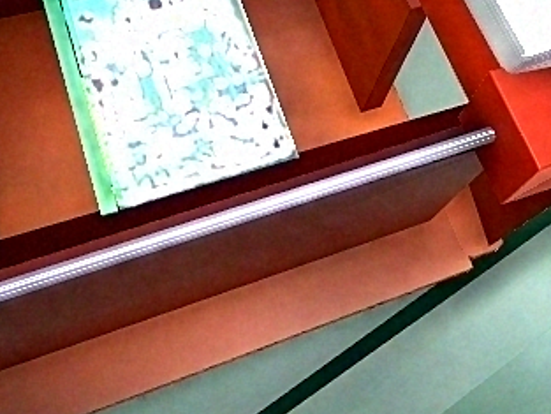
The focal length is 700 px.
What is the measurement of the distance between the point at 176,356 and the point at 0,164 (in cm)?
13.4

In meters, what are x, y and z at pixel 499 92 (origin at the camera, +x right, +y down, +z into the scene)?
(0.074, -0.038, 0.222)

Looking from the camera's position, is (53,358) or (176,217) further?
(53,358)

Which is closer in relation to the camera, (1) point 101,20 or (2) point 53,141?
(1) point 101,20

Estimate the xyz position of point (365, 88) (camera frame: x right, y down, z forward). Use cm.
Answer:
(5.0, -6.5, 37.9)

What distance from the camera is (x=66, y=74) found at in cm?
27.0

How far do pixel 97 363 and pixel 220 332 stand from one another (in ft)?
0.19

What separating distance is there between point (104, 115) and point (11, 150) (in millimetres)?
132

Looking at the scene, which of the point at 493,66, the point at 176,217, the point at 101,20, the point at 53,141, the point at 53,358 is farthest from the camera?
the point at 53,141

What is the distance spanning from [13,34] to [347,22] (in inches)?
7.30

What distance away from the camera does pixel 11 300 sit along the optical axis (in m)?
0.24

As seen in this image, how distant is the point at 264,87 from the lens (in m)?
0.28

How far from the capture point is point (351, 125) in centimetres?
39.8

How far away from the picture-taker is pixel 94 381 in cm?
34.7

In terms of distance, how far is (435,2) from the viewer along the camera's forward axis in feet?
0.84

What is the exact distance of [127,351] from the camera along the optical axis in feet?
1.15

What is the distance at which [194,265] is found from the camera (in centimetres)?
28.1
